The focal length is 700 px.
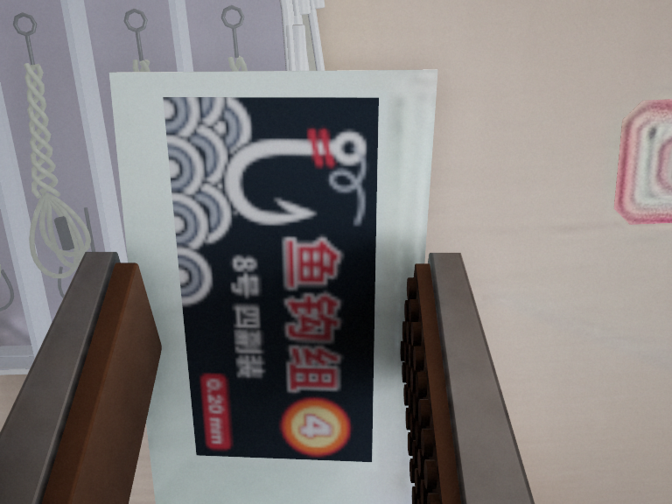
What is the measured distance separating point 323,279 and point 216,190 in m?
0.02

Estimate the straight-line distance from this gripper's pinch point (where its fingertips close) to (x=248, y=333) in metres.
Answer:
0.008

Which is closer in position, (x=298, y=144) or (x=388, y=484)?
(x=298, y=144)

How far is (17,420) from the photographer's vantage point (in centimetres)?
7.9

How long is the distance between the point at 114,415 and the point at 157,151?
0.04 metres

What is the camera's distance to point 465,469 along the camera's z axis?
0.247 feet

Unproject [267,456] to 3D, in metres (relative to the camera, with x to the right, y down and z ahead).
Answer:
(-0.012, 0.034, 0.119)

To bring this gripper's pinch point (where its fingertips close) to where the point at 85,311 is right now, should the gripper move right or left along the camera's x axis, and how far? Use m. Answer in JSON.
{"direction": "left", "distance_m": 0.023}

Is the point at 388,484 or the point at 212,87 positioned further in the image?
the point at 388,484

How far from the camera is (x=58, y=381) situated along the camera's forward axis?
8.3cm

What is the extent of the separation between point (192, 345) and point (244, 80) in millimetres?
42

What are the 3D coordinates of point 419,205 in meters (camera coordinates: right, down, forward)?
(0.012, -0.007, 0.102)

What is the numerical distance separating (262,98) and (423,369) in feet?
0.14

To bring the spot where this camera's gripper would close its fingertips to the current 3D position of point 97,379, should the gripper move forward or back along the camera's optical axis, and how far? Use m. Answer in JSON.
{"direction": "back", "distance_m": 0.021}

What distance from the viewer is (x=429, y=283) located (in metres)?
0.10

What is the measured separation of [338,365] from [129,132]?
0.155 ft

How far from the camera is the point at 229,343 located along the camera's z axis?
11.1cm

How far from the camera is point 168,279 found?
0.354ft

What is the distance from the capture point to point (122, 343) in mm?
92

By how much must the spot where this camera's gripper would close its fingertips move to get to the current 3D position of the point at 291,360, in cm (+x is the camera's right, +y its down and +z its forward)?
(0.2, 0.9, 0.6)

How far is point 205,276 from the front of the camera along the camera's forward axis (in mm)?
107

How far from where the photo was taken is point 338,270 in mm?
106

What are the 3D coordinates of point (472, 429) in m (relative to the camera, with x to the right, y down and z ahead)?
(0.015, 0.020, 0.079)

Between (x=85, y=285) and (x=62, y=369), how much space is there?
14 millimetres
